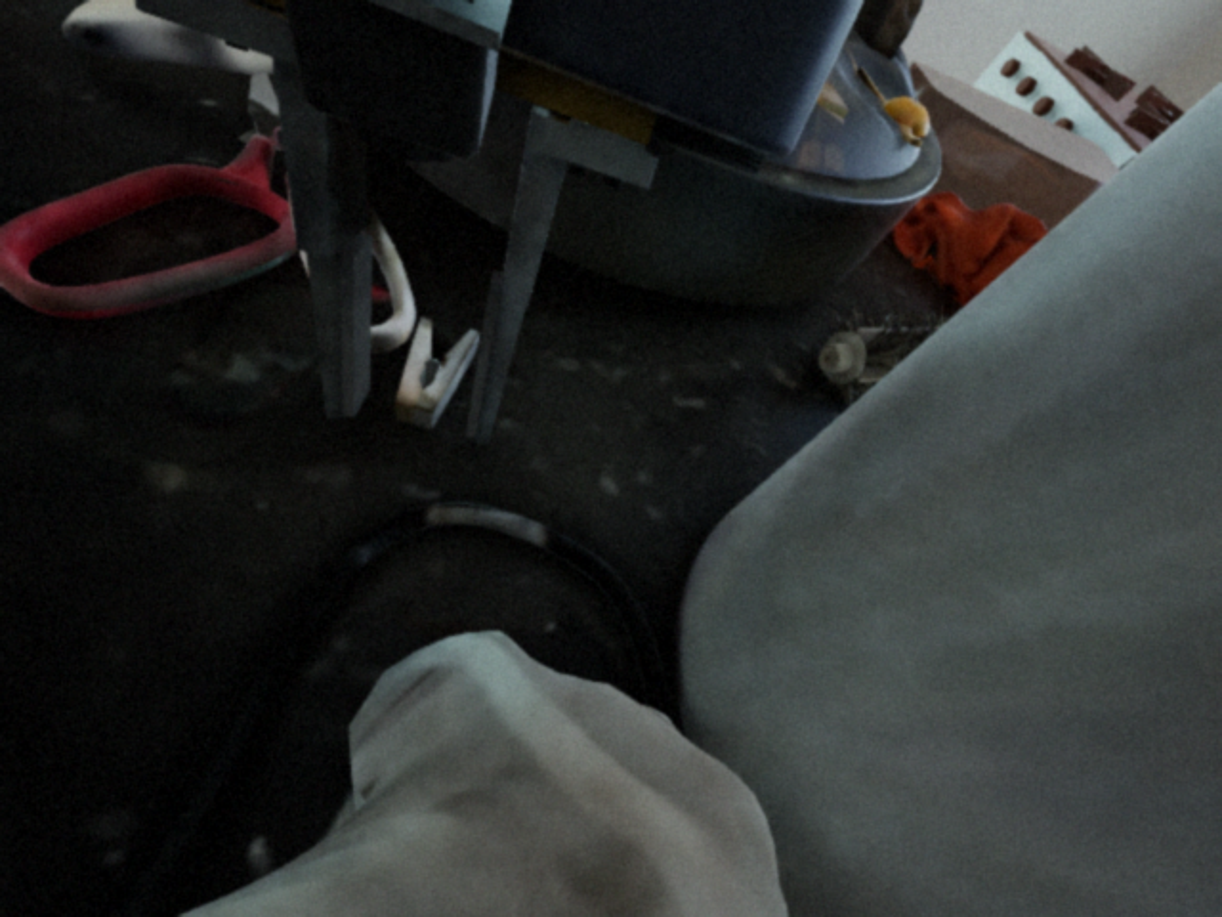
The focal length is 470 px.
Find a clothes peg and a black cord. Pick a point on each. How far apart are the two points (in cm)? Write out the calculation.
Clothes peg: pixel (432, 371), depth ≈ 16.4 cm
Black cord: pixel (199, 778), depth ≈ 9.8 cm
Offset across the image ≈ 9.9 cm
Depth offset = 16.4 - 9.8 = 6.6 cm
Straight-line distance = √(offset across the image² + depth offset²) = √(9.9² + 6.6²) = 11.9 cm
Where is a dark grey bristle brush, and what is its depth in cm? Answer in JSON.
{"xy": [879, 342], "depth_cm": 22.6}
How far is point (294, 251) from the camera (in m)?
0.176
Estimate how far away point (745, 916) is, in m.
0.061
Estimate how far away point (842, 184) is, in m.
0.196
